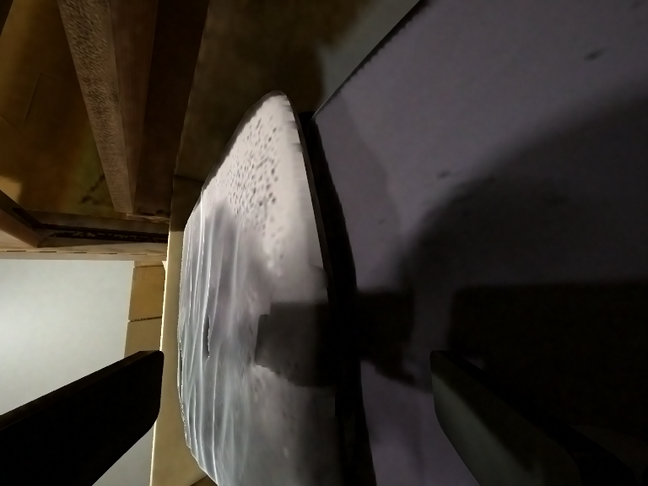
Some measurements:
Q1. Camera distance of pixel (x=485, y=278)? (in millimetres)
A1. 68

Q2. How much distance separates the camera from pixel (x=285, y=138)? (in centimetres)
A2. 10.6

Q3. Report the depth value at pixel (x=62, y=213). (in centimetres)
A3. 28.6

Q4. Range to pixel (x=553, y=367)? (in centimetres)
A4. 5.5

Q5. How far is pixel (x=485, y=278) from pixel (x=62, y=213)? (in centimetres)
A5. 49.5

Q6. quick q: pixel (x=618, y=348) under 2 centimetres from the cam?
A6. No

